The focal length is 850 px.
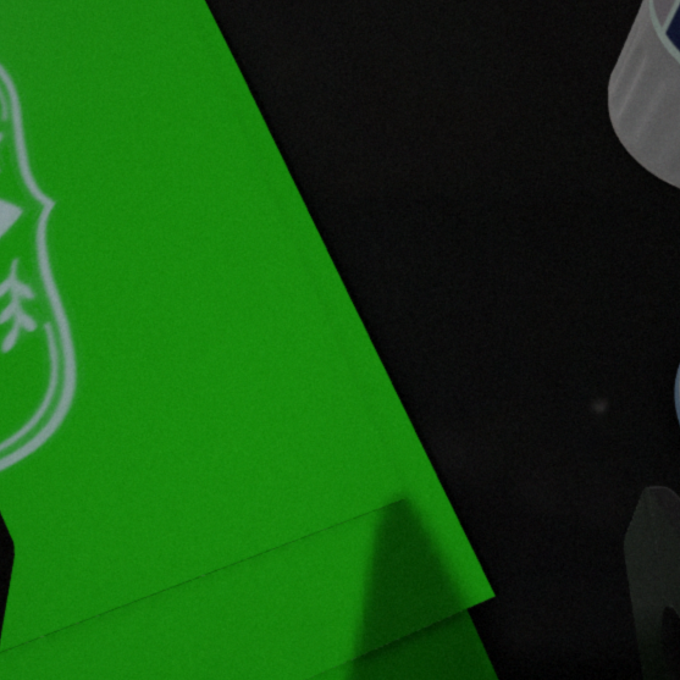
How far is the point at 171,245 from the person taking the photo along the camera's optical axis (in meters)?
0.303

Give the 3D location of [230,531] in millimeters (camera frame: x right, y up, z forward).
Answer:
(-33, -58, 258)

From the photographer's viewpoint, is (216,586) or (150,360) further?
(150,360)

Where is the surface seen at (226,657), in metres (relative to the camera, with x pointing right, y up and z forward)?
(-0.032, -0.090, 0.242)

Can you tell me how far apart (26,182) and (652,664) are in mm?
272

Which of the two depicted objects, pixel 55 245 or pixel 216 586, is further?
pixel 55 245

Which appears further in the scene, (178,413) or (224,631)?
(178,413)

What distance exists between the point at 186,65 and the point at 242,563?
20.1 centimetres

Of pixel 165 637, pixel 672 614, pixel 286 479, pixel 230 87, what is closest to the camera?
pixel 672 614

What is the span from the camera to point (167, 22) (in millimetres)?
354

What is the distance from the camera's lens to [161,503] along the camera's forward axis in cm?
26.0

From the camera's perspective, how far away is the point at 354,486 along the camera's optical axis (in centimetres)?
26.7

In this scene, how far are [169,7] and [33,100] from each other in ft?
0.240

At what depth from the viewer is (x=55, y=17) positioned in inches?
13.87

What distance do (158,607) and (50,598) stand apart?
0.031 meters

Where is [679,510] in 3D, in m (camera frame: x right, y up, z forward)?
(0.043, -0.021, 0.107)

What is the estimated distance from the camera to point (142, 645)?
24.2 centimetres

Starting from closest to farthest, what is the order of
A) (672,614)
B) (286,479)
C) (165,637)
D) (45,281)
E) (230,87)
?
(672,614) < (165,637) < (286,479) < (45,281) < (230,87)

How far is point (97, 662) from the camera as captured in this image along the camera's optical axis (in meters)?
0.239

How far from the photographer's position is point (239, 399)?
0.912 ft

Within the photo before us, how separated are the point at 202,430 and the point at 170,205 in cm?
8.9

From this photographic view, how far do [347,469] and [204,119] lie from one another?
0.496 ft

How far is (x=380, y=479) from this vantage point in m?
0.269
